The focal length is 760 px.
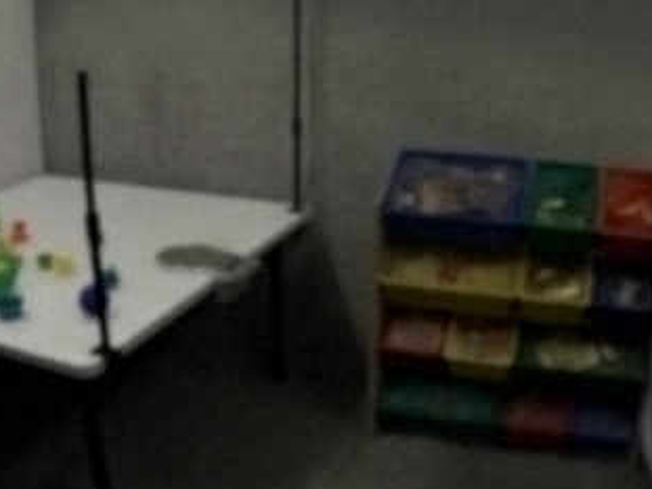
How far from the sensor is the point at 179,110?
2.689 m

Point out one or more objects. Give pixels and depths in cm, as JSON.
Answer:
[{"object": "grey plate", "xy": [191, 254], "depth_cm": 208.9}]

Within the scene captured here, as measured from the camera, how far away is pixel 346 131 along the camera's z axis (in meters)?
2.476

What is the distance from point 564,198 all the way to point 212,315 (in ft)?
4.769

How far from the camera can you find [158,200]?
2663 mm

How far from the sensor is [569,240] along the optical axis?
202.8 cm

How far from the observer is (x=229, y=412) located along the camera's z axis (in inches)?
100.23

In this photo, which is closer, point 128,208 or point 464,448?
point 464,448

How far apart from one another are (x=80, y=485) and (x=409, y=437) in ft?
3.438

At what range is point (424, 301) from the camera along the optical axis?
2.238m

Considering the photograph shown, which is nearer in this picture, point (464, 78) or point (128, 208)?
point (464, 78)

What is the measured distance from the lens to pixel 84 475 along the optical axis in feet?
7.135

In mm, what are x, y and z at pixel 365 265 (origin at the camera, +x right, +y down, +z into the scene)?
(137, 72, 2606)

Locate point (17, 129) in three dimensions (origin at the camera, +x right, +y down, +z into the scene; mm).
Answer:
(-1227, -449, 2830)

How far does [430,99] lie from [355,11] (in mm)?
371

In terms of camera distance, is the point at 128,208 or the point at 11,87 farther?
the point at 11,87

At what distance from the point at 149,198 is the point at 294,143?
1.989 ft

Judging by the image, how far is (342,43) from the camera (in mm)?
2385
